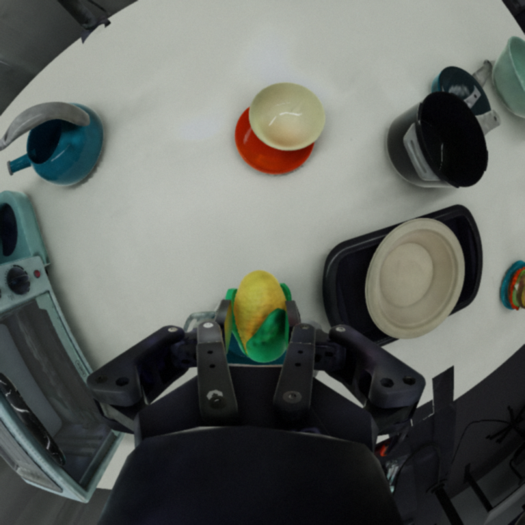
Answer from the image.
The beige bowl at (422, 288) lies roughly 27.0 cm from the fingertips.
Centering the tool tip on the teal kettle calls for a sideways translation of 31.5 cm left.
For a straight-on approach to the black pot at (443, 141), shift the end effector 25.9 cm right and 17.5 cm up.
For the TCP to aim directly at the small cream bowl at (297, 113), the required in-plane correction is 4.4 cm right and 18.2 cm up.
The teal kettle is at a depth of 27.5 cm.
